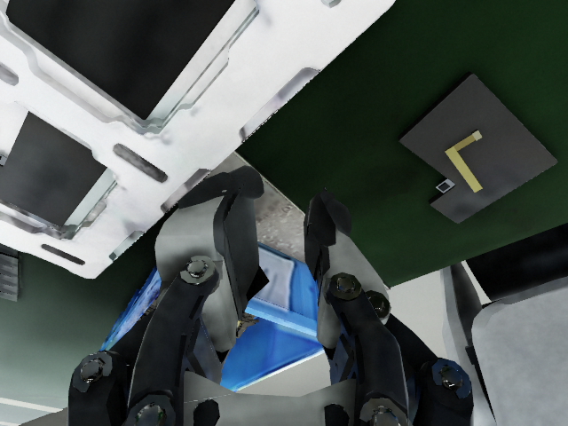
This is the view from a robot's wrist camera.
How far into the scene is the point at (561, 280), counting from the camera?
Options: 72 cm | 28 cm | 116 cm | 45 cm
28 cm
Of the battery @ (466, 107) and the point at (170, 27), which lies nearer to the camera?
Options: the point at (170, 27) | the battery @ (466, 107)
the point at (170, 27)
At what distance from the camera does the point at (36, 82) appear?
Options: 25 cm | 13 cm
13 cm
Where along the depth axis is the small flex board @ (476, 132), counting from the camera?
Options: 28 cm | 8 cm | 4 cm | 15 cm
15 cm
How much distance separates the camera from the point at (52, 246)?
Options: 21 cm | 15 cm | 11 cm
21 cm
